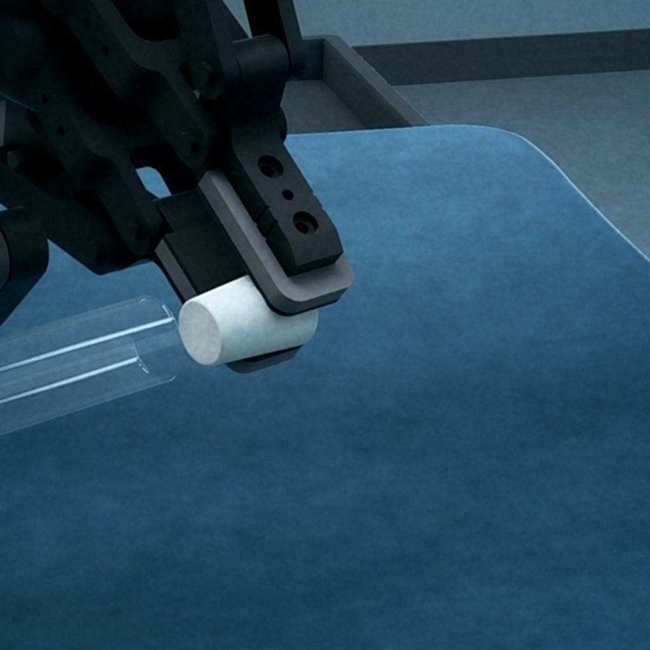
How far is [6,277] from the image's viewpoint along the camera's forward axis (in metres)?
0.356

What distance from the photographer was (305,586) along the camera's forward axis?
70.2 centimetres

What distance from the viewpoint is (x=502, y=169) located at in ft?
3.722

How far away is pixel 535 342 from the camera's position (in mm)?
901

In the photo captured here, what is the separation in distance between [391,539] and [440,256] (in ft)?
0.958

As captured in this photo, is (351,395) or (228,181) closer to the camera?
(228,181)

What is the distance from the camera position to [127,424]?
2.715 feet

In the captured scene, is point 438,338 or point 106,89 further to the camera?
point 438,338

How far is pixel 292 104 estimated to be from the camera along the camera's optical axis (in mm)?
1620

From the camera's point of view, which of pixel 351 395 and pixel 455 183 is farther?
pixel 455 183

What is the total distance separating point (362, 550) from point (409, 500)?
0.136 feet

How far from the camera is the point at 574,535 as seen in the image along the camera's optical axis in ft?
2.407

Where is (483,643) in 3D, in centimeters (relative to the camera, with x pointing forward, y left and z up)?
(66.5, -4.6, -9.3)

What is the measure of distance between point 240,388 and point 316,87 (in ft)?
2.719

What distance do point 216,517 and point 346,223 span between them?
32.6 cm

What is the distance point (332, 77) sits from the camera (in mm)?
1654

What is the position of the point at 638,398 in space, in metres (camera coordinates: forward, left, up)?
(0.844, -0.117, -0.028)
